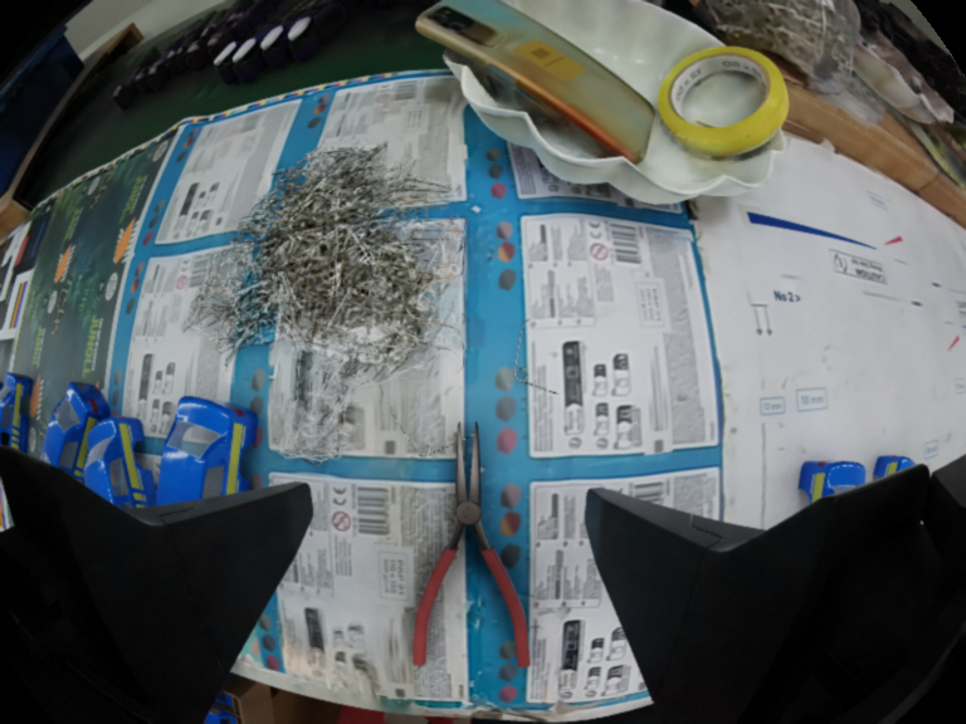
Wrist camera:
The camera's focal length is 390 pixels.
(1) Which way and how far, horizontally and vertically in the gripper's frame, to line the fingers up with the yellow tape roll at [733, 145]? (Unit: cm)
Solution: In the gripper frame, pointing the fingers straight at the yellow tape roll at [733, 145] calls for a shift of 17.1 centimetres to the right and 17.2 centimetres up.
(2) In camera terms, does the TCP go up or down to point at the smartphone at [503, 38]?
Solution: Direction: up.
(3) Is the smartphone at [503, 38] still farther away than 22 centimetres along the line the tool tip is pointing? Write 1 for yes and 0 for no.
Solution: 0
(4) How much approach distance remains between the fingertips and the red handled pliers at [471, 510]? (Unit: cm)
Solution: Estimated 7.2 centimetres.
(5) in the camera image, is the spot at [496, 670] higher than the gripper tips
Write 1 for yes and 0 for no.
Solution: 0.
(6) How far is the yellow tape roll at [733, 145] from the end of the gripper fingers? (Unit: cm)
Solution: Around 26.3 centimetres, I'd say.
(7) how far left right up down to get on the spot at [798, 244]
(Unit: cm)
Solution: 23.8 centimetres to the right and 11.6 centimetres up in the gripper's own frame.
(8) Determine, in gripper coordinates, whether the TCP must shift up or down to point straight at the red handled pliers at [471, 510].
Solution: For pointing at the red handled pliers at [471, 510], the required vertical shift in the end effector's frame is down.
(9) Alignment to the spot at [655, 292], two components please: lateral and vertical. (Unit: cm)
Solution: Translate 10.8 centimetres to the right and 7.1 centimetres up.
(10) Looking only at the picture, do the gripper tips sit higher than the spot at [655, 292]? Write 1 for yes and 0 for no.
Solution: 0.
